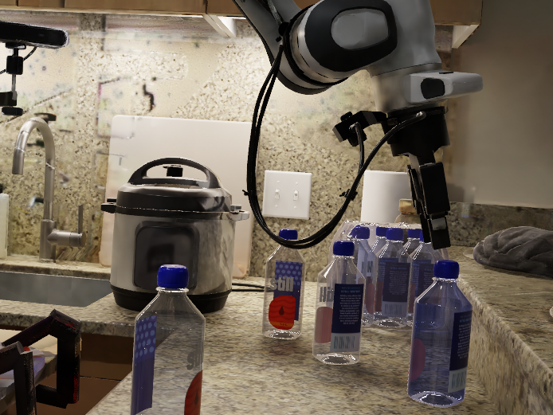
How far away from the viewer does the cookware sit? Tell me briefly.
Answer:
About 1303 mm.
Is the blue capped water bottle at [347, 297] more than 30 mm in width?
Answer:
Yes
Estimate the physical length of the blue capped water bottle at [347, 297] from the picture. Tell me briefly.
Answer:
Around 159 mm long.
